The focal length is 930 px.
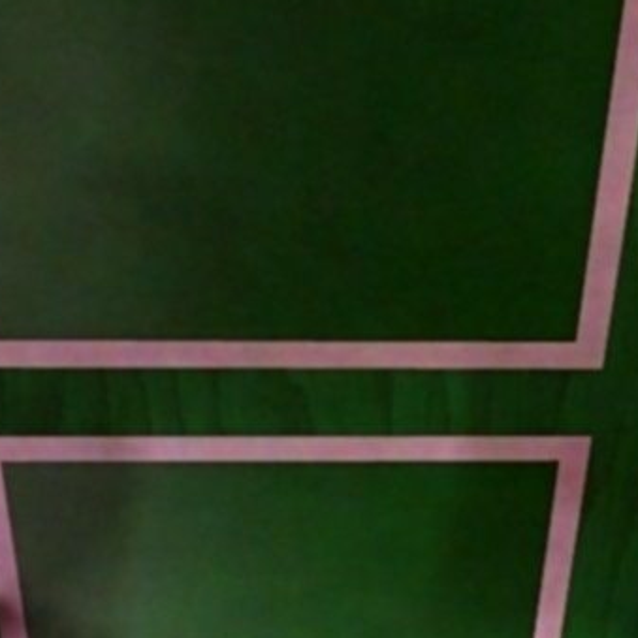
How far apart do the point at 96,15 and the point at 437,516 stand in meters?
0.052

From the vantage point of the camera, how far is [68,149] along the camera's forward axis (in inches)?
2.71

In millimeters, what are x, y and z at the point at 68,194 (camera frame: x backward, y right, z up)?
(-71, -19, 10)

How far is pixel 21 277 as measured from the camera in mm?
74

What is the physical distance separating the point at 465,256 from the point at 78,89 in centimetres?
3.2

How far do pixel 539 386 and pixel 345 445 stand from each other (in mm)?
17

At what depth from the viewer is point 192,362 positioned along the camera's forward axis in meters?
0.078

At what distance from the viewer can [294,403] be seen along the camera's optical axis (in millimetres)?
80

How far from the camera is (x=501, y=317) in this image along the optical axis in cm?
7.6

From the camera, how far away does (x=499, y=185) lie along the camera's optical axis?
0.071 meters

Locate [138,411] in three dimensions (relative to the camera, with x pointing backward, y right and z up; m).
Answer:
(-0.080, -0.015, -0.008)

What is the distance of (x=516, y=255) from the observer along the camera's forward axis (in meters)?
0.074

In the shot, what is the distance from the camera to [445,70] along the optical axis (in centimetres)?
6.6

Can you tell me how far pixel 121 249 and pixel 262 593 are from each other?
3.7cm

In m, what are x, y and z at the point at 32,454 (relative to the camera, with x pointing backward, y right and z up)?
(-0.082, -0.025, -0.012)

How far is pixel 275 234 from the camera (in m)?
0.072

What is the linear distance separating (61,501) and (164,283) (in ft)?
0.079
